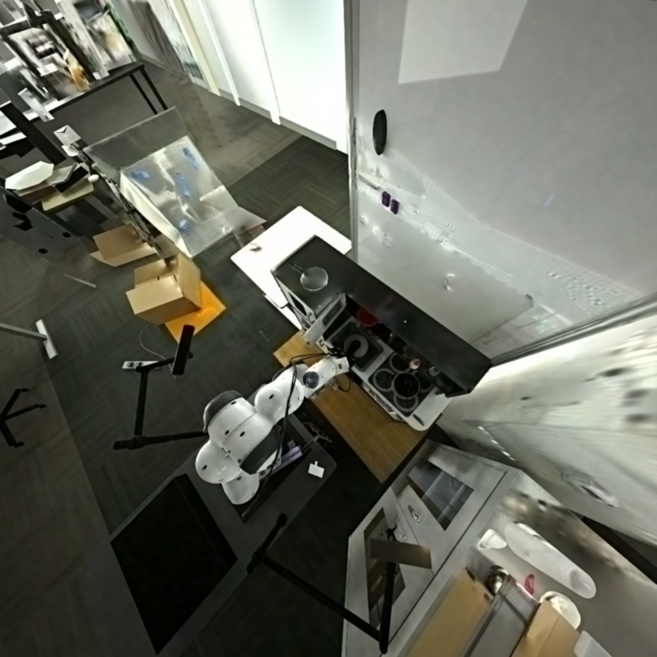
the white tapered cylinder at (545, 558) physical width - 7.2 cm
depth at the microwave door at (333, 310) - 94.4 cm
